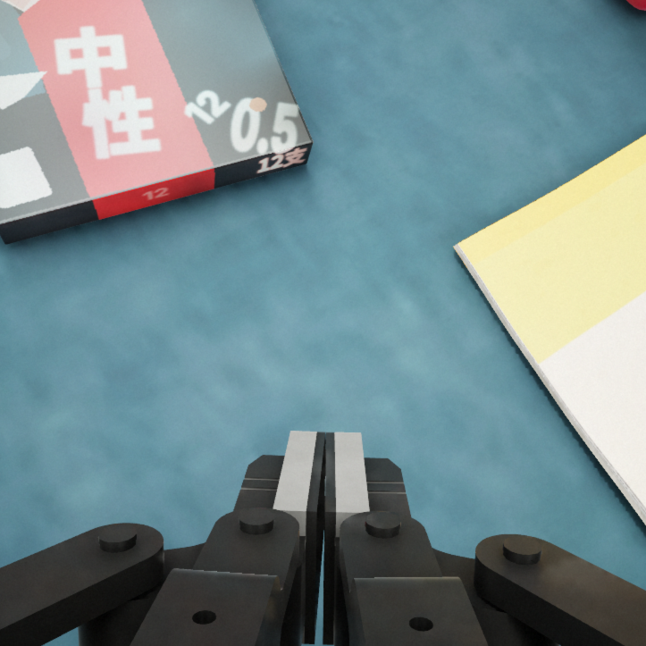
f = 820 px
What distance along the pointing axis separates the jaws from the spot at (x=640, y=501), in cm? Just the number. 9.8
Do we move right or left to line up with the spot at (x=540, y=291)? right
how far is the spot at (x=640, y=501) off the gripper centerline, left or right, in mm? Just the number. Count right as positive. +97
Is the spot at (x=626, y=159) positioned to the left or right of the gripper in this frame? right
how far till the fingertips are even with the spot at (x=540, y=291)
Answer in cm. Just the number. 12.8
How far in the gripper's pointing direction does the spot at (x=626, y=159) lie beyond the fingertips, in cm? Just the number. 15.9
